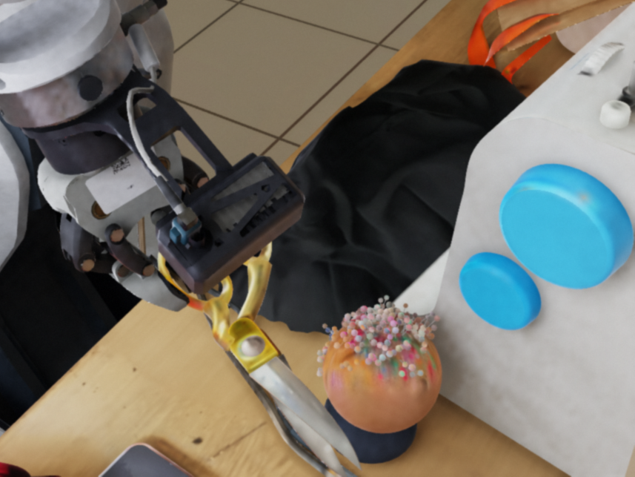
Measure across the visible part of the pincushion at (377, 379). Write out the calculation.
Actual span ≈ 7.8 cm
Opposite edges: (323, 379), (441, 379)
Span in pixels = 441 − 323 = 118 px
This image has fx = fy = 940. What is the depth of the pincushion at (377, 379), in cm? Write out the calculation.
Distance = focal length × actual span / span in pixels = 940 × 7.8 / 118 = 62.1 cm
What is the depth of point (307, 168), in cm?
84.8
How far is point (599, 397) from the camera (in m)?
0.57
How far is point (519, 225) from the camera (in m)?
0.51
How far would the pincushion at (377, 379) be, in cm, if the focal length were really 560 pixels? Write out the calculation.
Distance = focal length × actual span / span in pixels = 560 × 7.8 / 118 = 37.0 cm
